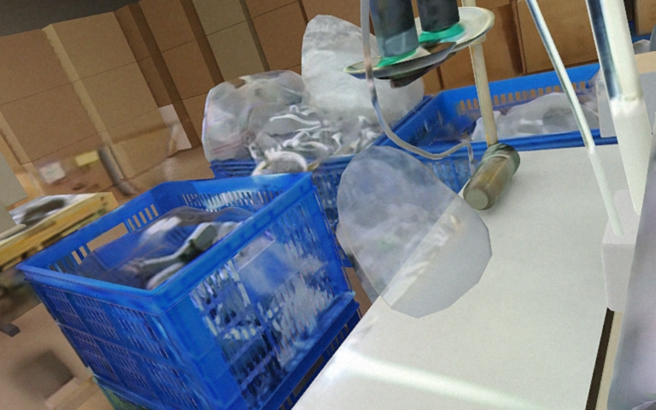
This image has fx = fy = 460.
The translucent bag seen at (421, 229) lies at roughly 45.9 centimeters from the camera.
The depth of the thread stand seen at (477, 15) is 55.8 centimeters.
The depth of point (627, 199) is 22.9 centimeters.
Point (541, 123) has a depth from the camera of 144.1 centimeters.
